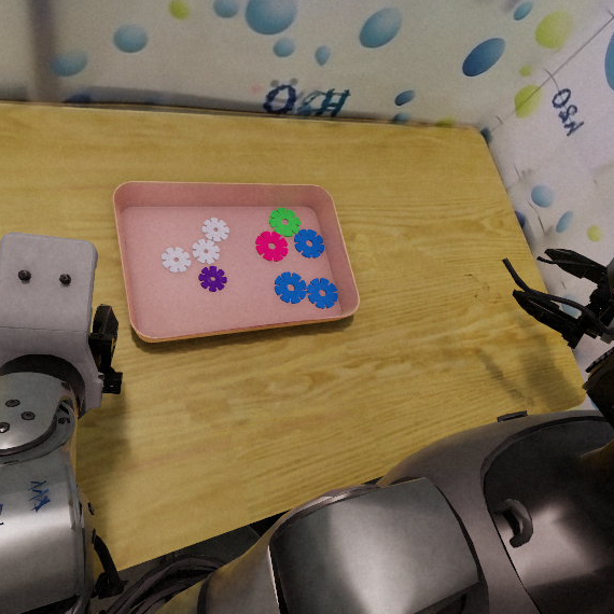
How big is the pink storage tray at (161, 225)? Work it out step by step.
Physical size ≈ 26.2 cm
Opposite edges: (121, 264), (343, 237)
Apparent size = sqrt((343 - 121)^2 + (264 - 237)^2) = 224 px
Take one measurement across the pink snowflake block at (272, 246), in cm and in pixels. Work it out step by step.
Physical size ≈ 4.0 cm
Opposite edges: (256, 246), (287, 246)
Apparent size = 287 - 256 = 31 px
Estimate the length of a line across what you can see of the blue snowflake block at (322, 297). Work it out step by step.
Physical size ≈ 4.2 cm
Opposite edges: (322, 277), (322, 309)
Apparent size = 309 - 277 = 32 px
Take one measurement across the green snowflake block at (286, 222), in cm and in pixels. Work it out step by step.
Physical size ≈ 4.2 cm
Opposite edges: (269, 222), (300, 222)
Apparent size = 300 - 269 = 31 px
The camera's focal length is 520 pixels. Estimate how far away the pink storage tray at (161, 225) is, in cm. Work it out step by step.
Distance from the camera = focal length * physical size / apparent size = 520 * 26.2 / 224 = 60.8 cm
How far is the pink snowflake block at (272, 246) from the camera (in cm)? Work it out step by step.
Distance from the camera = focal length * physical size / apparent size = 520 * 4.0 / 31 = 67.1 cm
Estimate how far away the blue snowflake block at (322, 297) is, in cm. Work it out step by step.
Distance from the camera = focal length * physical size / apparent size = 520 * 4.2 / 32 = 68.2 cm
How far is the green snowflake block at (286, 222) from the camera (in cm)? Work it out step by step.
Distance from the camera = focal length * physical size / apparent size = 520 * 4.2 / 31 = 70.5 cm
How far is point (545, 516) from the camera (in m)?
0.268
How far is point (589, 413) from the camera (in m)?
0.356
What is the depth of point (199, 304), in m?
0.588
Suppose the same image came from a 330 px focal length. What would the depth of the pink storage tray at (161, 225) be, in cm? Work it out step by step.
Distance from the camera = focal length * physical size / apparent size = 330 * 26.2 / 224 = 38.6 cm
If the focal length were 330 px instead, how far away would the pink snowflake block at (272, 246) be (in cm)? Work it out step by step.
Distance from the camera = focal length * physical size / apparent size = 330 * 4.0 / 31 = 42.6 cm
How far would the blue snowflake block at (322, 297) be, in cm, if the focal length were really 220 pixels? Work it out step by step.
Distance from the camera = focal length * physical size / apparent size = 220 * 4.2 / 32 = 28.9 cm
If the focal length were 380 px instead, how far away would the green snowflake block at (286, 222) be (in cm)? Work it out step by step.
Distance from the camera = focal length * physical size / apparent size = 380 * 4.2 / 31 = 51.5 cm
